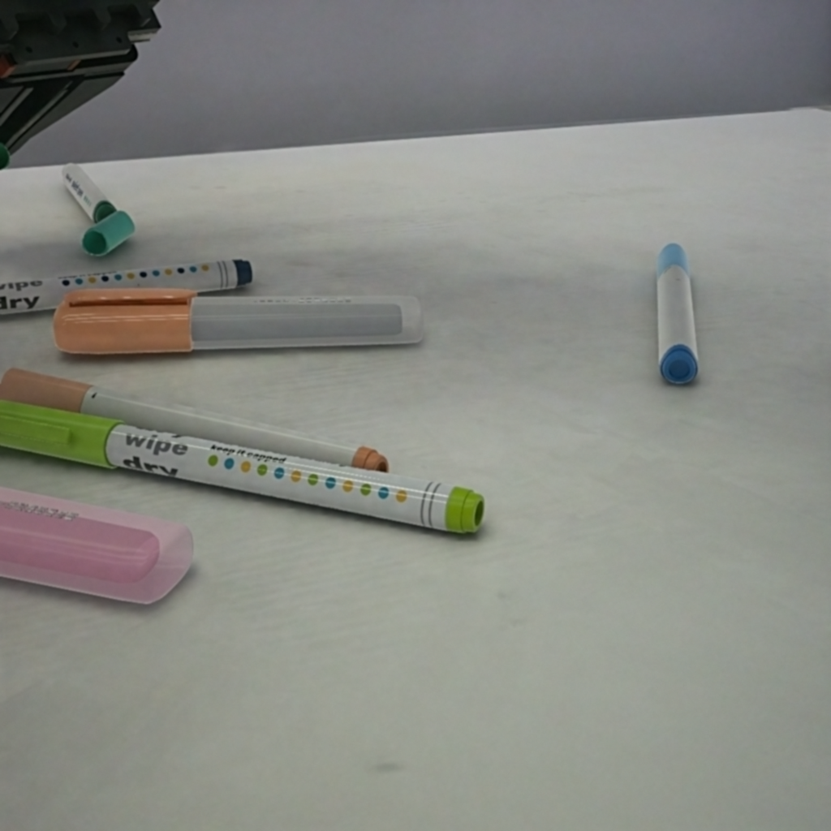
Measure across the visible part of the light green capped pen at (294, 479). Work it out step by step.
Real size ≈ 1.1 cm
Endpoints: (291, 499), (299, 456)
Size in pixels = √((299 − 291)² + (499 − 456)²) = 44 px
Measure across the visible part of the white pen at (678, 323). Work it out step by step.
Real size ≈ 1.2 cm
Endpoints: (658, 324), (693, 323)
Size in pixels = √((693 − 658)² + (324 − 323)²) = 35 px
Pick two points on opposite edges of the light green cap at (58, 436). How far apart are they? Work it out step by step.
Real size ≈ 1.2 cm
Endpoints: (55, 456), (63, 410)
Size in pixels = √((63 − 55)² + (456 − 410)²) = 47 px
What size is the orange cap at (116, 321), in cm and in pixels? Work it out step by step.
Real size ≈ 4.3 cm
Endpoints: (53, 321), (189, 321)
Size in pixels = 189 − 53 = 136 px
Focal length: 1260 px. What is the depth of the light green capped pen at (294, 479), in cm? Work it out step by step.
Distance from the camera = focal length × real size ÷ size in pixels = 1260 × 1.1 ÷ 44 = 31.5 cm
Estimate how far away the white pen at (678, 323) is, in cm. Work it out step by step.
Distance from the camera = focal length × real size ÷ size in pixels = 1260 × 1.2 ÷ 35 = 43.2 cm
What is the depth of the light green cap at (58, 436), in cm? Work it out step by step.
Distance from the camera = focal length × real size ÷ size in pixels = 1260 × 1.2 ÷ 47 = 32.2 cm
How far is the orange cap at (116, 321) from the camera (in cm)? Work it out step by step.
Distance from the camera = focal length × real size ÷ size in pixels = 1260 × 4.3 ÷ 136 = 39.8 cm
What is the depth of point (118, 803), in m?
0.213
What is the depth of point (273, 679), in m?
0.246
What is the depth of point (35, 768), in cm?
22.2
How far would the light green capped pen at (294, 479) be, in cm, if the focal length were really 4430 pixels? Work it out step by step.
Distance from the camera = focal length × real size ÷ size in pixels = 4430 × 1.1 ÷ 44 = 110.8 cm
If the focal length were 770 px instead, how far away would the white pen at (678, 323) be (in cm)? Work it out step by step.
Distance from the camera = focal length × real size ÷ size in pixels = 770 × 1.2 ÷ 35 = 26.4 cm
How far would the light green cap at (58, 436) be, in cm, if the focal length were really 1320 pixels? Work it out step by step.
Distance from the camera = focal length × real size ÷ size in pixels = 1320 × 1.2 ÷ 47 = 33.7 cm
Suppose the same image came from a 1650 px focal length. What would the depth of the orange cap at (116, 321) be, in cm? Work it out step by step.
Distance from the camera = focal length × real size ÷ size in pixels = 1650 × 4.3 ÷ 136 = 52.2 cm
